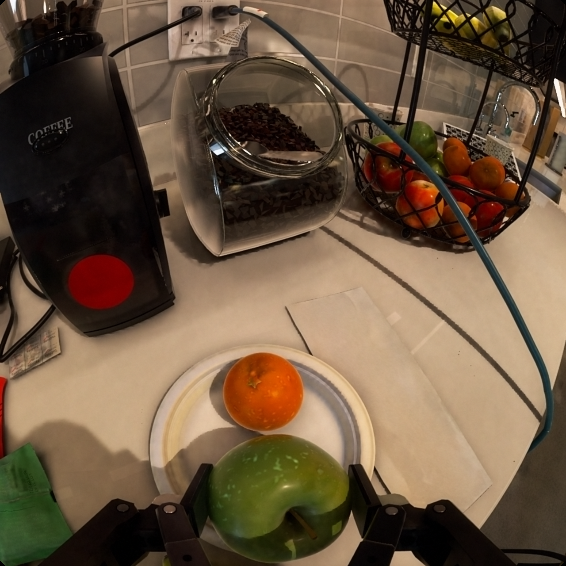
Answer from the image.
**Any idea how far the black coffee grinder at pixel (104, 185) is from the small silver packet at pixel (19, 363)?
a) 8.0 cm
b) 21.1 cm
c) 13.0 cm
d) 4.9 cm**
b) 21.1 cm

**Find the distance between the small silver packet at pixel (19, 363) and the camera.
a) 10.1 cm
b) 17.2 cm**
b) 17.2 cm

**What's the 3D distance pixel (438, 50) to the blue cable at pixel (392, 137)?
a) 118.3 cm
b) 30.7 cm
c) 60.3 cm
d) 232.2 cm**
b) 30.7 cm

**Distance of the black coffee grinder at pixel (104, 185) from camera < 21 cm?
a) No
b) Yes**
b) Yes

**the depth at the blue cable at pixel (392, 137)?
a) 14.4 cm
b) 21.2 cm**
b) 21.2 cm

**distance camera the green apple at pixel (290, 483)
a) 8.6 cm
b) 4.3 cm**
a) 8.6 cm

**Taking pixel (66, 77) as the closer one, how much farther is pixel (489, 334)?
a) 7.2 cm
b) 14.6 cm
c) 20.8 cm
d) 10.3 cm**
b) 14.6 cm

